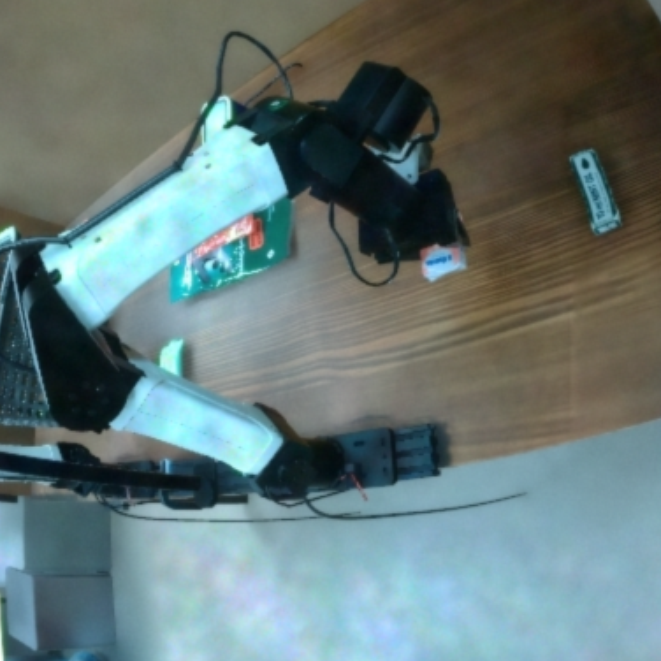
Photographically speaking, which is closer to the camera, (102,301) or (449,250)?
(102,301)

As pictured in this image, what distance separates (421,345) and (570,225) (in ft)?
0.75

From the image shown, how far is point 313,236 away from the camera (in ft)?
2.71

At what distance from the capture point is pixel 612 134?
0.55m

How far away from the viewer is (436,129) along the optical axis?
1.474 ft

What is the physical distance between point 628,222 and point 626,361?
14.8cm

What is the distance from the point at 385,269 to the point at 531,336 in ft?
0.74

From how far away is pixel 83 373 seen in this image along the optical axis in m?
0.36

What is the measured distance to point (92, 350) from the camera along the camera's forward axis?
0.36 m

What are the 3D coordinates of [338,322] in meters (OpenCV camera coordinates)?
(0.011, -0.011, 0.760)

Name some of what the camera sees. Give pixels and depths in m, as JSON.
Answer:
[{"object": "green glove package", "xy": [217, 269], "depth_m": 0.940}]

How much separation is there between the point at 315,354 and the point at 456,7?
569 mm

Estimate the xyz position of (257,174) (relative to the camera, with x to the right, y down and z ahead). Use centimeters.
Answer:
(-5.2, -11.0, 38.1)

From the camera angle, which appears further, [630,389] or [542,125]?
[542,125]

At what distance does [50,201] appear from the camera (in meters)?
1.40

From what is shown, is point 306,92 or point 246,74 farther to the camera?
point 246,74

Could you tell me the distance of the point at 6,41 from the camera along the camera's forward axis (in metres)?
0.84

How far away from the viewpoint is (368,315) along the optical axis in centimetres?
72.9
